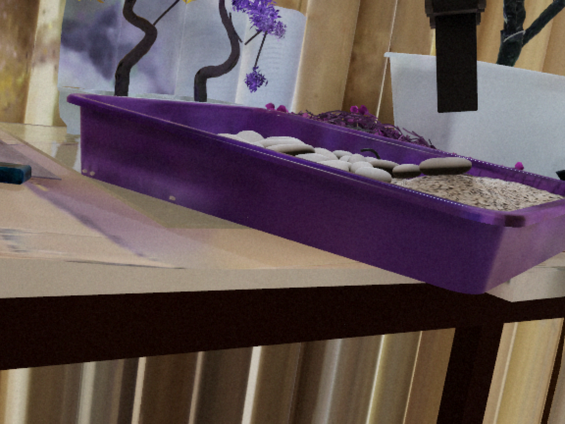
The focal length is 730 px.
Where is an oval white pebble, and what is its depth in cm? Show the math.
Pixel: (434, 168)
Edges: (418, 166), (471, 166)
Apparent size = 471 - 418 = 53 px
Actual size ≈ 3.3 cm
Depth = focal length * actual size / apparent size = 730 * 3.3 / 53 = 45.5 cm
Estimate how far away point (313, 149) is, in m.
0.51
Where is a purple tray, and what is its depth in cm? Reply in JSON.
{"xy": [153, 132], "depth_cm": 43.5}
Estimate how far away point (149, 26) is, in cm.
70.7
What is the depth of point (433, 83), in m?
0.79
